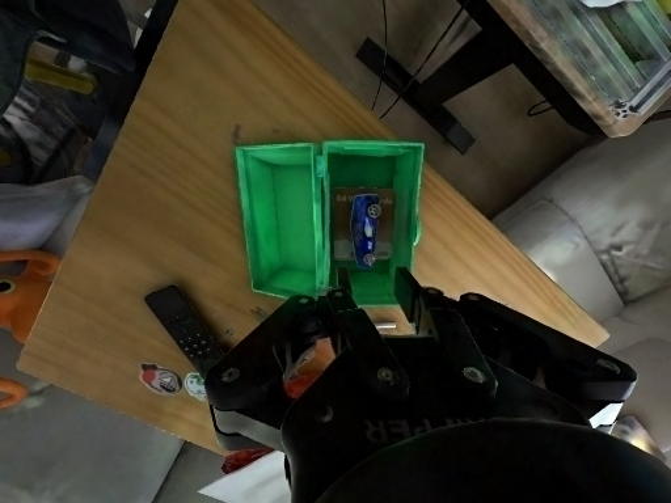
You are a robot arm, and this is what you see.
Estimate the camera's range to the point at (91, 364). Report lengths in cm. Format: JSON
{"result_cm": 30.5}
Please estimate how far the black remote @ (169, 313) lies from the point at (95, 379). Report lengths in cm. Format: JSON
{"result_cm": 16.5}
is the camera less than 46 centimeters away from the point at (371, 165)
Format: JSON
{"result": true}
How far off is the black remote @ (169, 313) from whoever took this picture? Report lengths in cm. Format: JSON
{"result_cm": 27.3}
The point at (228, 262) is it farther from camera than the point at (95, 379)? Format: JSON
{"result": false}
